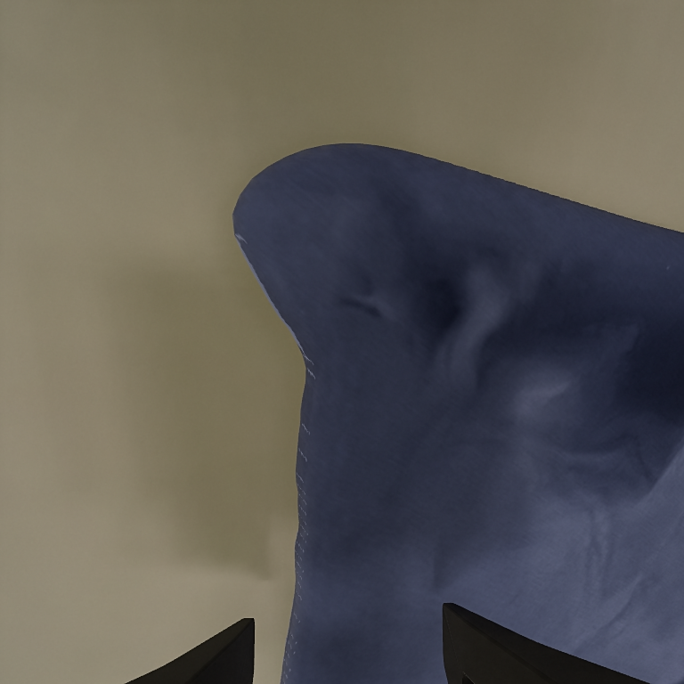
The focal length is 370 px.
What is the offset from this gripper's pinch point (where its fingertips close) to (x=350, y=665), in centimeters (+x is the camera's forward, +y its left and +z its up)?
(1.4, -0.1, -1.9)

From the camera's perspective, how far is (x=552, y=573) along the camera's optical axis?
116 mm

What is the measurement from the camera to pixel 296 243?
0.07m

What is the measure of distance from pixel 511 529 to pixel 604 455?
0.03m

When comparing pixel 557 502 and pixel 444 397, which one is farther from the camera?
pixel 557 502

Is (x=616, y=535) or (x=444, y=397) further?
(x=616, y=535)

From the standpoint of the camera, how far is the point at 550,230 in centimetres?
8.0

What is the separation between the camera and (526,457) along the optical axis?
0.322 ft

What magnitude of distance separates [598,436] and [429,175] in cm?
8.5

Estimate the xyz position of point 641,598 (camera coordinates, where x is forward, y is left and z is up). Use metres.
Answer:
(0.134, -0.107, -0.092)

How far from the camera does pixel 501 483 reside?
99mm

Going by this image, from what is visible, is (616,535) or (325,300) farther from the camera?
(616,535)

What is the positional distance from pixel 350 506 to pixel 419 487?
18 millimetres

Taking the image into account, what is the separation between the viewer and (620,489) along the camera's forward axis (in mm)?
112

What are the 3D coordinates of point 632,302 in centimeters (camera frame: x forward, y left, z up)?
(9.1, -7.1, 1.0)

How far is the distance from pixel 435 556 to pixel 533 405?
48 millimetres

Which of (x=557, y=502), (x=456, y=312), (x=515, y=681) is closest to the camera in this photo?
(x=515, y=681)

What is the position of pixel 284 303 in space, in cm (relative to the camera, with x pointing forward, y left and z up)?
(7.3, 1.1, 0.8)

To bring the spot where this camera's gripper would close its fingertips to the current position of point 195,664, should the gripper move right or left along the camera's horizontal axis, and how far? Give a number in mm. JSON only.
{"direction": "left", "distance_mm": 25}

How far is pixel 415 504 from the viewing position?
9.3 centimetres

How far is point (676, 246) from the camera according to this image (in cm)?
9.1

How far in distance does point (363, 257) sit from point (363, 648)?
0.348ft

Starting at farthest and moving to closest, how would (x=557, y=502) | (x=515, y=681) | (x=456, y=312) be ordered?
(x=557, y=502) → (x=456, y=312) → (x=515, y=681)

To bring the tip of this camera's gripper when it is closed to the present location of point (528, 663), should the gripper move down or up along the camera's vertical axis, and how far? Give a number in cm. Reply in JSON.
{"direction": "up", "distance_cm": 2.7}

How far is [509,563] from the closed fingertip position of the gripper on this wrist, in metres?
0.05

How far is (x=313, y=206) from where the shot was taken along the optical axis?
0.219 ft

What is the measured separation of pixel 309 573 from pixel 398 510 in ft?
0.09
